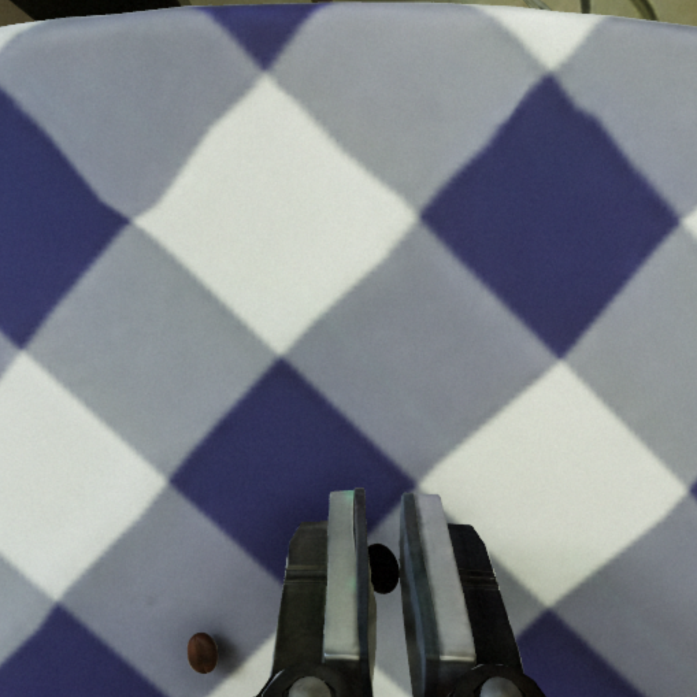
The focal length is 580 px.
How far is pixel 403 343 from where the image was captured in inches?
5.12

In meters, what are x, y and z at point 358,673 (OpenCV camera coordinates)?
(0.001, 0.043, 0.076)

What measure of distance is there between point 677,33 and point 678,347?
0.07 meters

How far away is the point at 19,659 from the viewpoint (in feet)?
0.46

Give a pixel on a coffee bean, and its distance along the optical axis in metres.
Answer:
(207, 657), 0.134 metres

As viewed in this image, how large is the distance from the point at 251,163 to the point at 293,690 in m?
0.10

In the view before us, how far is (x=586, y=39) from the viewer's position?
0.12 m

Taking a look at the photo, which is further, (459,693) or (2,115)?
(2,115)

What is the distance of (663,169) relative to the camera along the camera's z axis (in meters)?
0.12

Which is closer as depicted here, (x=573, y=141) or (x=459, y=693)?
(x=459, y=693)

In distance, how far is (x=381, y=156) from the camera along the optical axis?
0.13 m

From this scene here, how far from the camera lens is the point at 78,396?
13.2 centimetres

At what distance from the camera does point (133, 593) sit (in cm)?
13.8

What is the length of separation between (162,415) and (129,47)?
0.08m

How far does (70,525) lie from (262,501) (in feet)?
0.15

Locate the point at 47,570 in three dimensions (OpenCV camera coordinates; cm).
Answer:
(-7.1, 5.3, 13.7)

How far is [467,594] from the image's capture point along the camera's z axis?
0.09m
